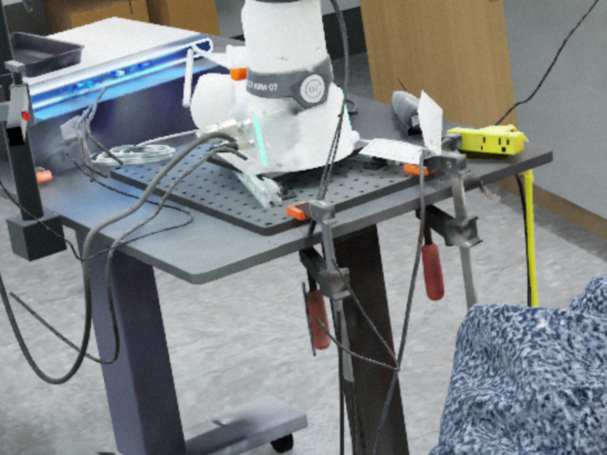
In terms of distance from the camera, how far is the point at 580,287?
174.32 inches

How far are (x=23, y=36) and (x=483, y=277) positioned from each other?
152.3cm

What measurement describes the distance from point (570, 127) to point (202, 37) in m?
1.39

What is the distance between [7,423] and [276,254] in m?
1.68

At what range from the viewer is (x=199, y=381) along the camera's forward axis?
4.27 meters

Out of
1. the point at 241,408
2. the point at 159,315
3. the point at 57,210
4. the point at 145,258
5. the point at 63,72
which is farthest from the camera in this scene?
the point at 241,408

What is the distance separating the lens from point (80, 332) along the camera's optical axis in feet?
15.23

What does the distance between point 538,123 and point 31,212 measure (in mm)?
1973

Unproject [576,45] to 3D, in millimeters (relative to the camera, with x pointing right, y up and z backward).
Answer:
(586, 391, -4363)

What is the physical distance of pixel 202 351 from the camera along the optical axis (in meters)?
4.42

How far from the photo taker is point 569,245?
468.4 cm

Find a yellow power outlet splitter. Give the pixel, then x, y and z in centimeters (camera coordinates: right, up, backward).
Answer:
(488, 139), at (26.0, 12.5, -287.3)

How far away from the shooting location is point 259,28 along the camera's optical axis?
9.163 feet

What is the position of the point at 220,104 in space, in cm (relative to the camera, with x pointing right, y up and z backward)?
(-12.7, 18.7, -310.7)

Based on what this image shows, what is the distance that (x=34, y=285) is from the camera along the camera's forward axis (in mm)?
4996

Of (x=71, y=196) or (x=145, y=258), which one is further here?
(x=71, y=196)

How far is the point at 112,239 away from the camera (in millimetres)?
2810

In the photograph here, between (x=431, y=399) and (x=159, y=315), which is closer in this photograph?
(x=159, y=315)
